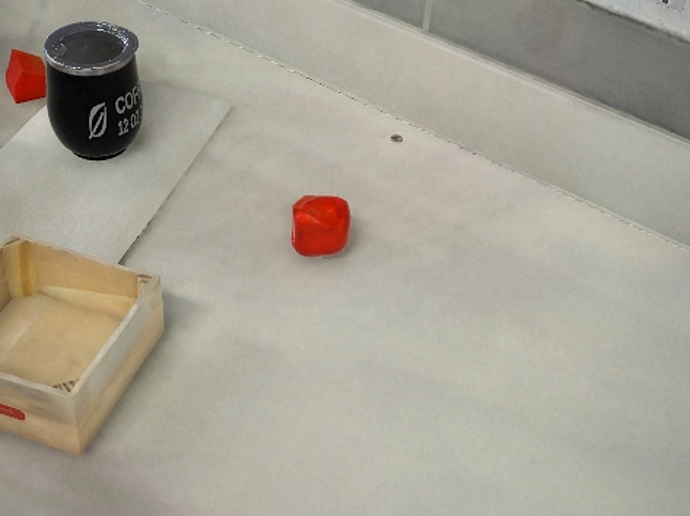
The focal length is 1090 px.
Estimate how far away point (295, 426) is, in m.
0.836
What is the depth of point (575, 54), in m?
1.009
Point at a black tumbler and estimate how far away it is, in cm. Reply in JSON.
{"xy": [114, 95], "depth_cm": 100.1}
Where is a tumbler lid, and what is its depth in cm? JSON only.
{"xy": [89, 41], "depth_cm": 101.7}
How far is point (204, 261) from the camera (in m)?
0.966
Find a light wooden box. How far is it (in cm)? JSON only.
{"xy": [3, 368], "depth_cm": 84.9}
